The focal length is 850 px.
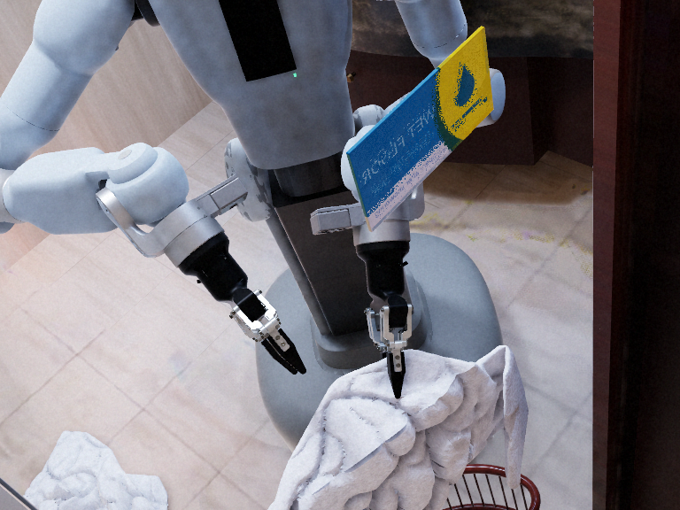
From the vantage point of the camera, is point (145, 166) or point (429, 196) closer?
point (145, 166)

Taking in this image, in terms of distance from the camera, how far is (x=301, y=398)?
5.961 feet

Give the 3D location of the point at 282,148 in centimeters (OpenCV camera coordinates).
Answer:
(-8.4, -15.8, 125.8)

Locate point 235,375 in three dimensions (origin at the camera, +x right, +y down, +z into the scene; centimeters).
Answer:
(-27.0, 31.4, 221.8)

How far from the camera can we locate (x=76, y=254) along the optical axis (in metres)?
2.656

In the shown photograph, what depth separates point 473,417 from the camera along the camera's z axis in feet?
3.798

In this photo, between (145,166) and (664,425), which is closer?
(145,166)

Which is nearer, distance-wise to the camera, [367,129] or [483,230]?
[367,129]

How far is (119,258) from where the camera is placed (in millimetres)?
2600

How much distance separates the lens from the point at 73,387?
7.597ft

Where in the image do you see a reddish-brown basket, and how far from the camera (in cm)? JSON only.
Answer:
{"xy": [490, 469], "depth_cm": 146.0}

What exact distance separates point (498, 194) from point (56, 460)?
1379mm

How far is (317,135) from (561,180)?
1337 millimetres

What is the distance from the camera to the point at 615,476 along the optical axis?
131.5 cm

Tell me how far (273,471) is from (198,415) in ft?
0.890

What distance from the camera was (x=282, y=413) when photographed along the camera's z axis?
182.7 cm

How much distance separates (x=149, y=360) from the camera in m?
2.316

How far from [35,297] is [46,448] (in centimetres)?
54.7
